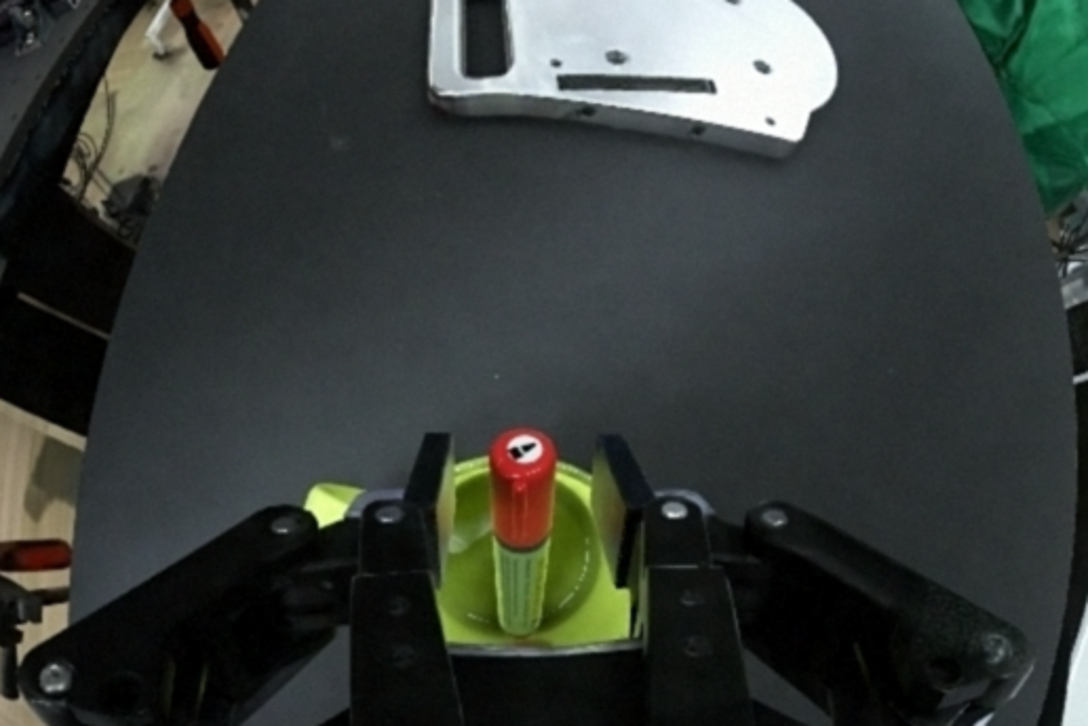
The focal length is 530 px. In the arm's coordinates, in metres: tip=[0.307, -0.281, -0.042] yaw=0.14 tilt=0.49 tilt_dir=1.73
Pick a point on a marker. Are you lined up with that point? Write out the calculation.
Marker: at (517, 623)
Spot straight below the gripper: (522, 467)
Gap right in the image ~ 0.000 m
Gap up in the image ~ -0.064 m
Image right, in the arm's axes = (cos(yaw), sin(yaw)) = (cos(0.14), sin(0.14)) = (0.990, 0.140)
Image up, in the arm's axes = (-sin(yaw), cos(yaw)) = (-0.140, 0.990)
Move = gap right * image right + gap up * image up = 0.000 * (0.990, 0.140) + (-0.064) * (-0.140, 0.990) = (0.009, -0.063) m
Target = tip + move = (0.307, -0.281) + (0.009, -0.063) = (0.316, -0.344) m
Distance to move = sqrt(0.009**2 + (-0.063)**2) = 0.064 m
Lined up (within 0.02 m)? 0.064 >= 0.02, so no
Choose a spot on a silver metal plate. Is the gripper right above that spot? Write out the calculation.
Silver metal plate: at (616, 66)
Spot straight below the gripper: (522, 467)
Gap right in the image ~ 0.060 m
Gap up in the image ~ 0.223 m
Image right, in the arm's axes = (cos(yaw), sin(yaw)) = (cos(0.14), sin(0.14)) = (0.990, 0.140)
Image up, in the arm's axes = (-sin(yaw), cos(yaw)) = (-0.140, 0.990)
Move = gap right * image right + gap up * image up = 0.060 * (0.990, 0.140) + 0.223 * (-0.140, 0.990) = (0.028, 0.229) m
Target = tip + move = (0.307, -0.281) + (0.028, 0.229) = (0.335, -0.052) m
Distance to move = sqrt(0.028**2 + 0.229**2) = 0.231 m
Lined up (within 0.02 m)? 0.231 >= 0.02, so no
